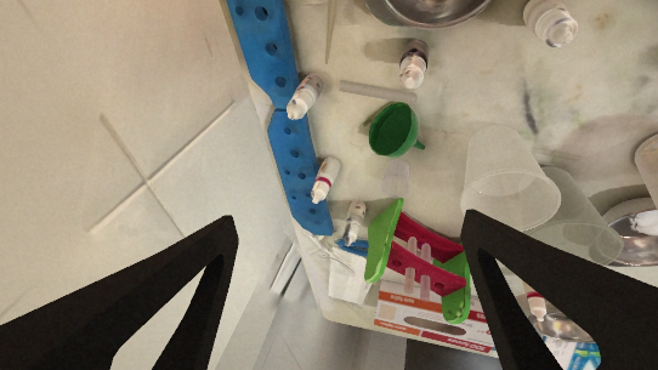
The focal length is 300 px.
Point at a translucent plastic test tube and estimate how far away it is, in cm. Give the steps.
Location: (361, 87)
Endpoints: (338, 85), (417, 99)
Size in the image = sqrt((417 - 338)^2 + (99 - 85)^2) = 80 px
Real size ≈ 7.6 cm
Depth = focal length * real size / size in the image = 300 * 7.6 / 80 = 28.5 cm
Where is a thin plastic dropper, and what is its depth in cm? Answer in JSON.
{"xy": [333, 0], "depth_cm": 24.0}
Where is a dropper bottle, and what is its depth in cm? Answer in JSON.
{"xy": [355, 206], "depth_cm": 39.0}
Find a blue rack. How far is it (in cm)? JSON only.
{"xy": [244, 3], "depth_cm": 25.1}
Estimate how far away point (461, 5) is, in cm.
21.5
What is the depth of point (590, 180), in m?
0.30
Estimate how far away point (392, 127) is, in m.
0.31
